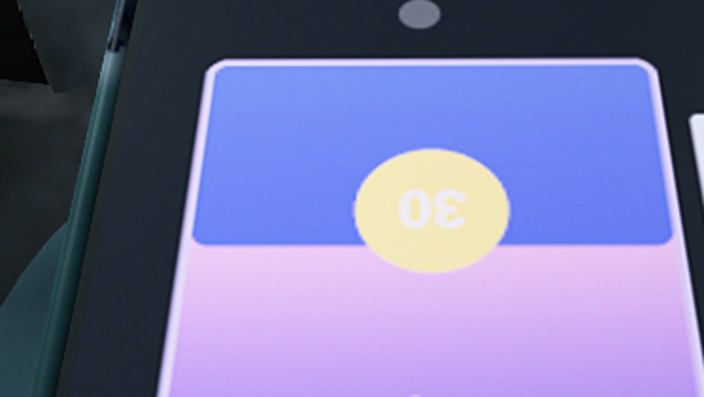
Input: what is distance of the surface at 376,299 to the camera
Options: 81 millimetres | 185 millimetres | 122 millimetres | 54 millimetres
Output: 122 millimetres
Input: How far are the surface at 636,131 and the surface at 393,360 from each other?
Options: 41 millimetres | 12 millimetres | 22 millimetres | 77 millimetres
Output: 41 millimetres
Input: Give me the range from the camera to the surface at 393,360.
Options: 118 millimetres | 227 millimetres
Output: 118 millimetres
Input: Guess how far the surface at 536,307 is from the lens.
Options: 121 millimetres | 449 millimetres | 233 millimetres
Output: 121 millimetres
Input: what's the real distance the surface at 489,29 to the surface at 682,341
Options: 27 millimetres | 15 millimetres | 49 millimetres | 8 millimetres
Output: 49 millimetres
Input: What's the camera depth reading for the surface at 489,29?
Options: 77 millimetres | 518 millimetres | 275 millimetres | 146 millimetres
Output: 146 millimetres
